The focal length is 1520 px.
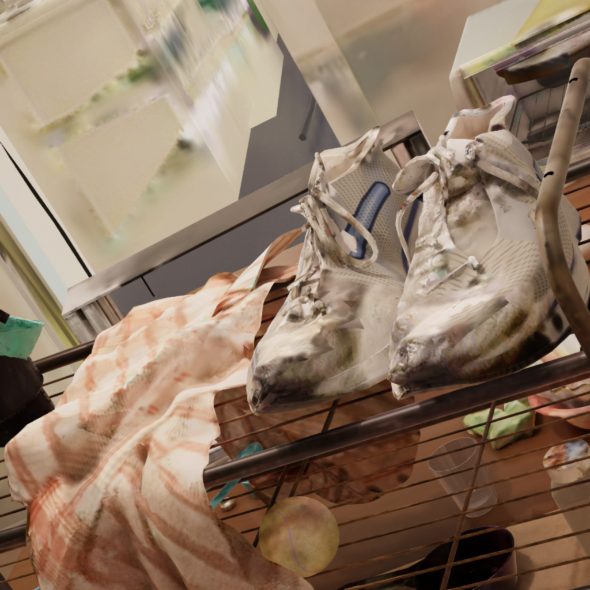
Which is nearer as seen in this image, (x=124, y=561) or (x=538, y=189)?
(x=538, y=189)

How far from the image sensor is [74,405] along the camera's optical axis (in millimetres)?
1159

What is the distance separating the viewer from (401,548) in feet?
4.821

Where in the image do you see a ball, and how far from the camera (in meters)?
[292,526], 1.196 meters

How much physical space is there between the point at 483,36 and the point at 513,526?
0.828 metres

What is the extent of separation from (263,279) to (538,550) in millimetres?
347

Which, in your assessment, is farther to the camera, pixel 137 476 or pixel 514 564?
pixel 514 564

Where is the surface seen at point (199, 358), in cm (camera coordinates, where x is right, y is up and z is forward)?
(-7.3, -4.8, 116.6)

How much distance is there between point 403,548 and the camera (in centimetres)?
146.7

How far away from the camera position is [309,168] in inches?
66.44

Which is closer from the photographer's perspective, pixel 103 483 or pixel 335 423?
pixel 103 483

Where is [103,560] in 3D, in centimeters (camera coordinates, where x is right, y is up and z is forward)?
(-13.8, -19.2, 109.7)

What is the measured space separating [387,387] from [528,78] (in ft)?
2.216

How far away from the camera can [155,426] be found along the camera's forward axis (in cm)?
110.7

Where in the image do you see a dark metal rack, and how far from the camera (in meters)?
(554,182), 0.943 meters

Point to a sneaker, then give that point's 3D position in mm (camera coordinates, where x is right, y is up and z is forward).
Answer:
[508,313], at (129, -11, 921)

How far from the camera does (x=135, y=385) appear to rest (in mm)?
1146

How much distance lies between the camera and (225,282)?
4.330 ft

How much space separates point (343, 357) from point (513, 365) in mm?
133

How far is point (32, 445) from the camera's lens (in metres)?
1.132
